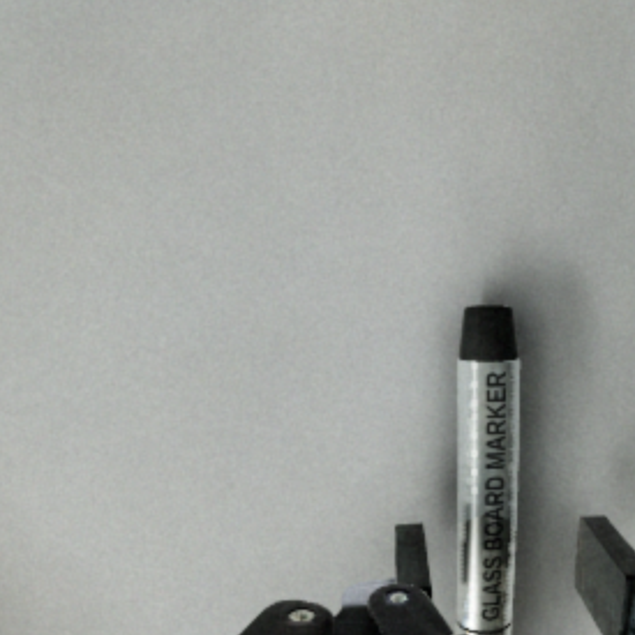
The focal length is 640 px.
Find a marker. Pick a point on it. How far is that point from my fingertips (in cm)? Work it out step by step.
Where the fingertips would meet: at (499, 550), depth ≈ 16.8 cm
Marker: at (479, 467), depth ≈ 15.3 cm
Forward = object depth - fingertip depth = 15.3 - 16.8 = -1.5 cm
Right of the fingertips ≈ -0.8 cm
Down from the fingertips ≈ -2.4 cm
Distance = sqrt(forward^2 + right^2 + down^2) = sqrt((-1.5)^2 + (-0.8)^2 + (-2.4)^2) = 2.9 cm
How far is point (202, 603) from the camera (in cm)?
17.8
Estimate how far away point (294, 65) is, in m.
0.144
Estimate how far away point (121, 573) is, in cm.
17.6
